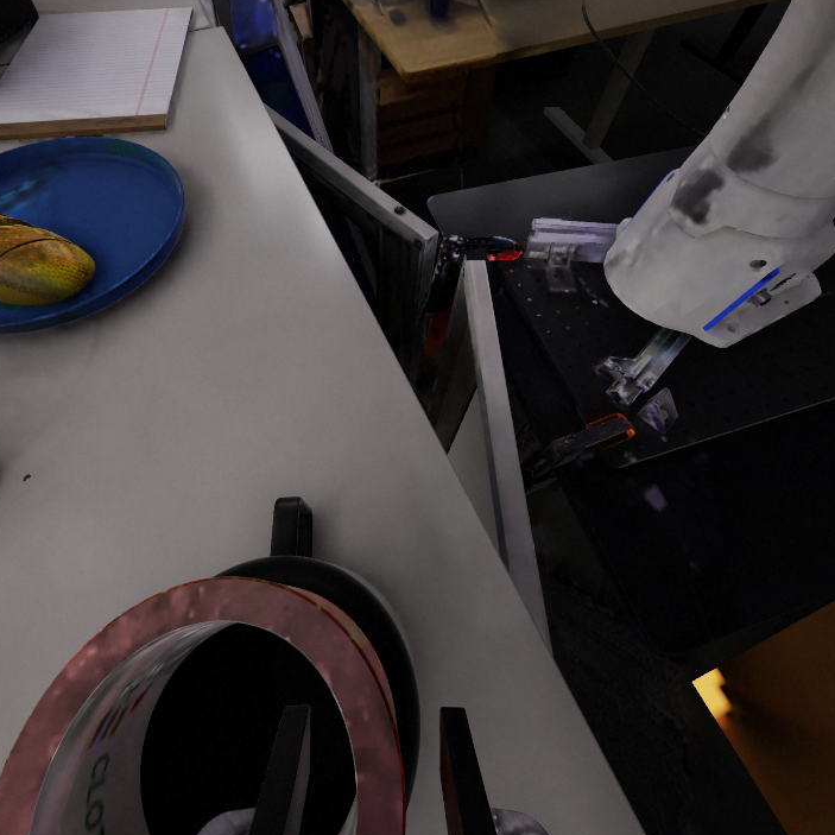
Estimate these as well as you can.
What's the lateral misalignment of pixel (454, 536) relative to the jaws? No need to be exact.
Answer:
Right by 5 centimetres
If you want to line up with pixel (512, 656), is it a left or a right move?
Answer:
Right
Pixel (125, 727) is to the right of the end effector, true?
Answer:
No
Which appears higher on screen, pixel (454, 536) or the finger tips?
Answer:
Pixel (454, 536)
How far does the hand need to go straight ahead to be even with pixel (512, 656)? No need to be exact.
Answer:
11 centimetres
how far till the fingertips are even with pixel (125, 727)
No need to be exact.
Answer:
1 centimetre
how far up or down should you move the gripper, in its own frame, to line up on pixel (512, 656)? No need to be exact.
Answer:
Down by 5 centimetres
